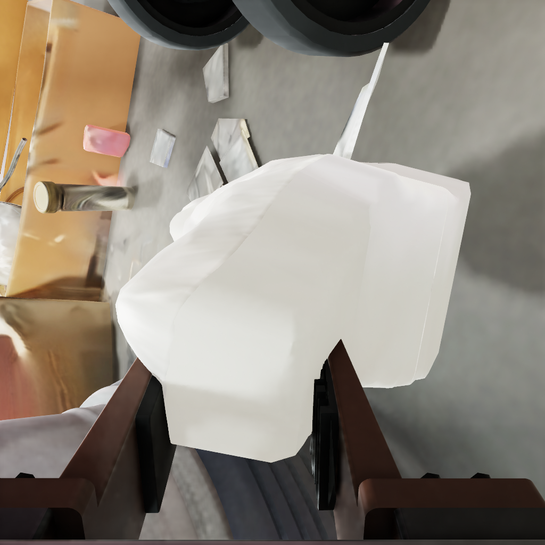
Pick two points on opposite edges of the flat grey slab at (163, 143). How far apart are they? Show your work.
Real size ≈ 5.0 cm
Opposite edges: (157, 164), (167, 132)
Size in the image = √((167 - 157)² + (164 - 132)²) = 34 px
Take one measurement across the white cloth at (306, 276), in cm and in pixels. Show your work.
Real size ≈ 8.8 cm
Opposite edges: (229, 182), (397, 386)
Size in the image = √((397 - 229)² + (386 - 182)²) = 264 px
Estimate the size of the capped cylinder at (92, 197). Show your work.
Real size ≈ 15.7 cm
Opposite edges: (32, 197), (135, 197)
Size in the image = 135 - 32 = 103 px
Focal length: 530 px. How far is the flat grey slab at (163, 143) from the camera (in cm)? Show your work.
Distance from the camera = focal length · real size / size in the image = 530 · 5.0 / 34 = 77.9 cm
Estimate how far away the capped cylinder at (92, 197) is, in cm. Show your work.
Distance from the camera = focal length · real size / size in the image = 530 · 15.7 / 103 = 80.8 cm
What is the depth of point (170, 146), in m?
0.773
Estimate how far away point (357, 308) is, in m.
0.149
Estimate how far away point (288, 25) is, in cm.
33.4
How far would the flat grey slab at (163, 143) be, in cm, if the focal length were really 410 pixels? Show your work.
Distance from the camera = focal length · real size / size in the image = 410 · 5.0 / 34 = 60.3 cm
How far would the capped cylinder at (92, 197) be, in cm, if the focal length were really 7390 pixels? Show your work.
Distance from the camera = focal length · real size / size in the image = 7390 · 15.7 / 103 = 1126.4 cm
